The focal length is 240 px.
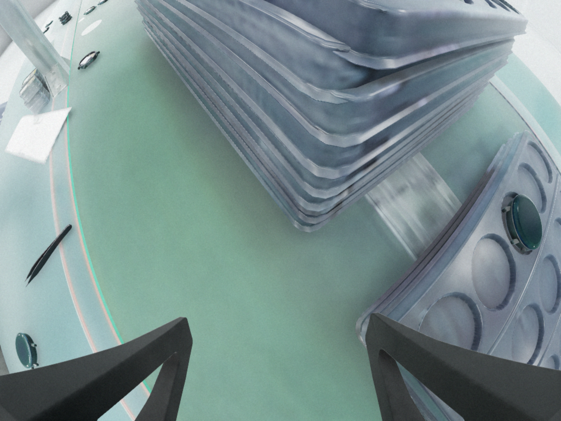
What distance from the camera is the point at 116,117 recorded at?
0.237 meters

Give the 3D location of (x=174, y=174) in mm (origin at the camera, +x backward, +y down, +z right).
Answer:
(-205, -32, -96)

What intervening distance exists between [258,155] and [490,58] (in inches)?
7.44

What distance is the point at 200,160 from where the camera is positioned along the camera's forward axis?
0.208m

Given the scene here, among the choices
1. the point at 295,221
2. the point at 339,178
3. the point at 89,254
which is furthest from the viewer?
the point at 89,254

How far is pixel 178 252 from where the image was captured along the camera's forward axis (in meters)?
0.183

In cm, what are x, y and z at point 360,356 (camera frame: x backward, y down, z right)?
(-15.2, 10.8, 5.9)

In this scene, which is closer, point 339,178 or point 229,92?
point 339,178

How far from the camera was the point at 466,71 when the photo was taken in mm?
95

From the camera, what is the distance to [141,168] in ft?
0.689

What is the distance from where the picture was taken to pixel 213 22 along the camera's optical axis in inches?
3.22

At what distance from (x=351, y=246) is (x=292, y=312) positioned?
0.066 meters

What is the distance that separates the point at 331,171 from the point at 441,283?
0.297 feet

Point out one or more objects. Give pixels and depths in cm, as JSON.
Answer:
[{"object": "metal post bracket", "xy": [60, 77], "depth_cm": 26.6}, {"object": "white sheet", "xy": [44, 131], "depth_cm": 24.2}, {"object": "black tweezers", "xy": [51, 246], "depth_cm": 17.8}]

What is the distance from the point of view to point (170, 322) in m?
0.075

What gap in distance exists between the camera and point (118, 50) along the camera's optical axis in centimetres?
29.5

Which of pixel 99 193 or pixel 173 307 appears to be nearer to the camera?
pixel 173 307

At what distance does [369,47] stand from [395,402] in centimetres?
10.5
